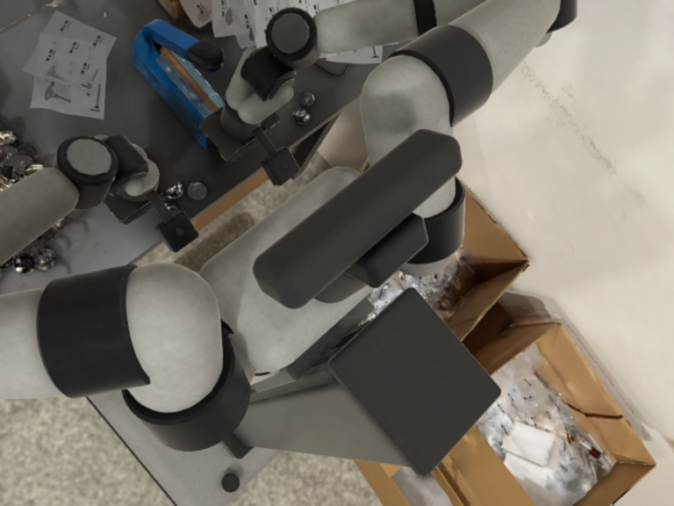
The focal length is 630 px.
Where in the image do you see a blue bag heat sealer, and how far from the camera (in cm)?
(154,46), 98.5 cm

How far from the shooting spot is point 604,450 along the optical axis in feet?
5.311

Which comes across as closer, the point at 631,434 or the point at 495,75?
the point at 495,75

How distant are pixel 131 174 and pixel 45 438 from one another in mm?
1087

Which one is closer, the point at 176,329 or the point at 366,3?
the point at 176,329

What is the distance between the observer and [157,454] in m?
1.421

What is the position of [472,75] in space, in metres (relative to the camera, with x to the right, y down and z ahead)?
(0.119, -0.157, 0.562)

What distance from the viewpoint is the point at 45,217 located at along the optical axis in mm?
623

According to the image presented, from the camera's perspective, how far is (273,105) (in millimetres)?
823

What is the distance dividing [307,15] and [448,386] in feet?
1.532

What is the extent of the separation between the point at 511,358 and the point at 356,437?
94.3 centimetres

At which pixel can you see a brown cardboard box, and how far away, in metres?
[577, 372], 1.586 metres

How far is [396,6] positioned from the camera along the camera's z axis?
740mm

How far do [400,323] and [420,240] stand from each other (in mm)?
132

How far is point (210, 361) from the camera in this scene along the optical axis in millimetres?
459

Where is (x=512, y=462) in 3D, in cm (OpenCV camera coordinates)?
(42.2, 50.3, 153.6)

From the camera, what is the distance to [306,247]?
406 mm

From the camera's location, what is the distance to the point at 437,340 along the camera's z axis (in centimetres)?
56.9
